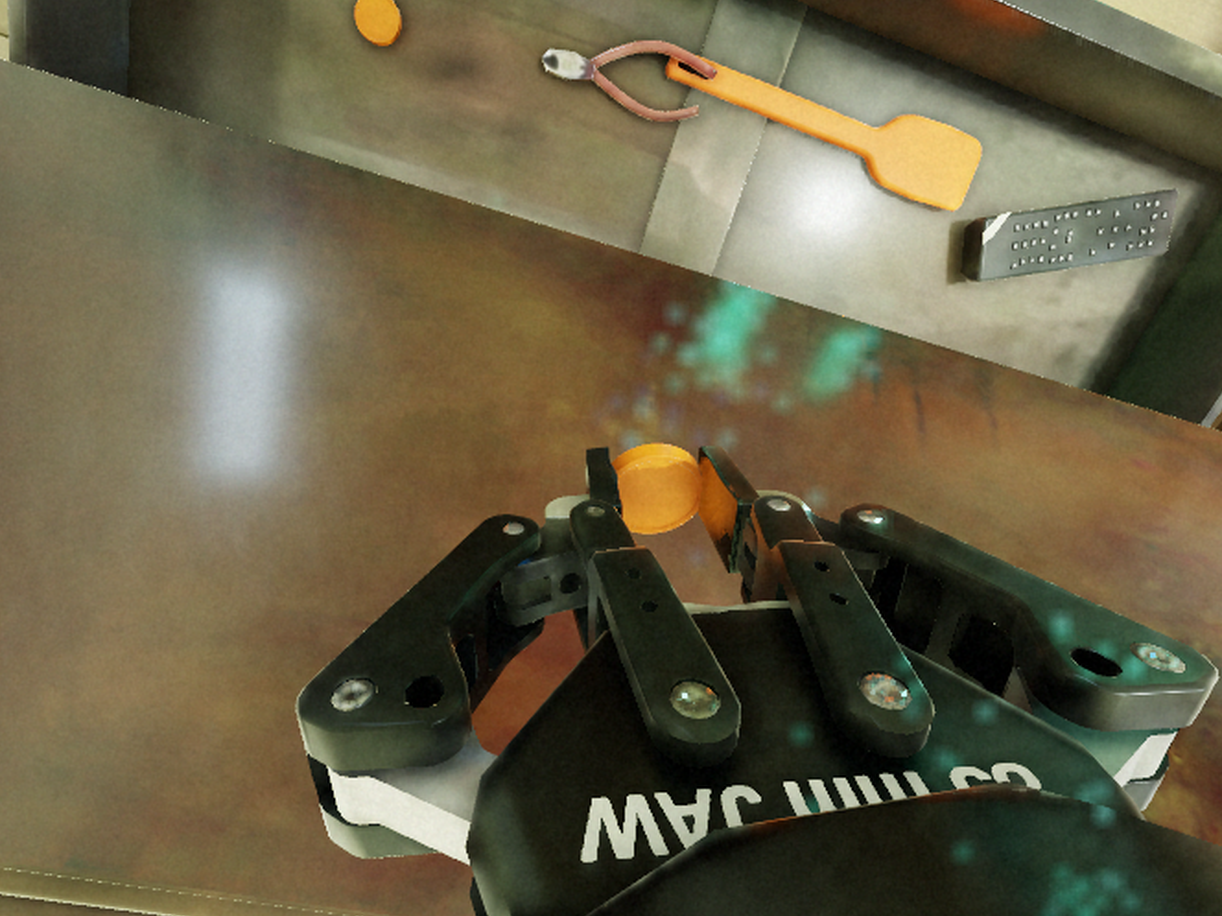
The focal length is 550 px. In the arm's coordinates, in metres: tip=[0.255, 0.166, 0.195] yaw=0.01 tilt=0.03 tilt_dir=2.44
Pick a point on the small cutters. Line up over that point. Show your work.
Small cutters: at (563, 59)
Where the gripper would land: (612, 372)
Error right in the picture ≈ -0.023 m
Error up in the picture ≈ 0.189 m
Picture right, in the arm's axes = (cos(yaw), sin(yaw)) = (cos(0.01), sin(0.01)) = (1.000, 0.010)
Picture up, in the arm's axes = (-sin(yaw), cos(yaw)) = (-0.010, 1.000)
Move = error right × picture right + error up × picture up = -0.023 × (1.000, 0.010) + 0.189 × (-0.010, 1.000) = (-0.025, 0.189) m
Target = tip + move = (0.255, 0.166) + (-0.025, 0.189) = (0.230, 0.355) m
Distance to move = √((-0.025)² + 0.189²) = 0.191 m
Lined up before the move (within 0.02 m)? 0.191 ≥ 0.02, so no
